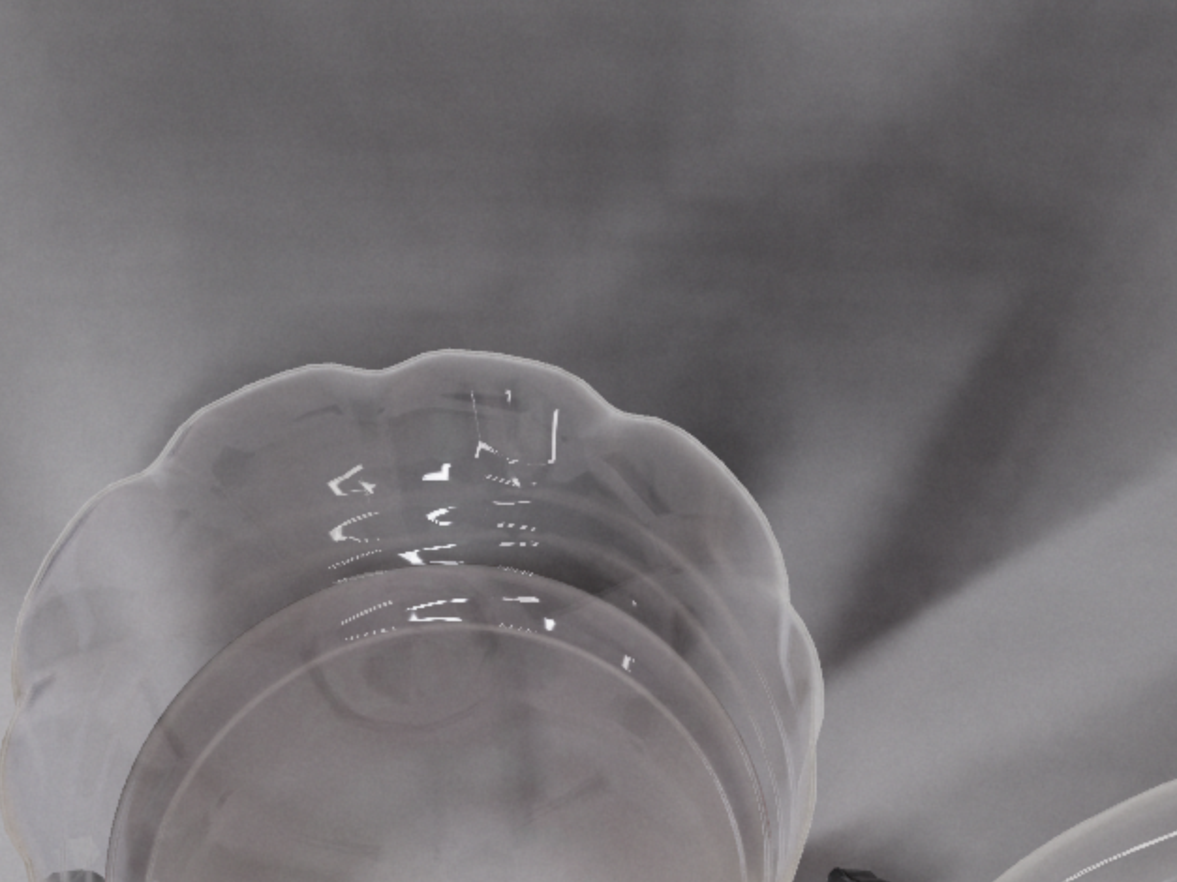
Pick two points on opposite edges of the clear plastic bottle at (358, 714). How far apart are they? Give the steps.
Real span ~ 5.6 cm
Endpoints: (13, 714), (824, 714)
Apparent span = 824 - 13 = 811 px
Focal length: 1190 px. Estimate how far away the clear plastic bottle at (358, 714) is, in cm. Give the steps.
Distance = focal length * real span / apparent span = 1190 * 5.6 / 811 = 8.2 cm
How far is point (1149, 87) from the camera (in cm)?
8.9
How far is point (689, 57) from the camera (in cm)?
8.8
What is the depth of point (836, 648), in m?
0.148
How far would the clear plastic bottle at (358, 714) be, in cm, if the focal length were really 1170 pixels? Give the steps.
Distance = focal length * real span / apparent span = 1170 * 5.6 / 811 = 8.1 cm
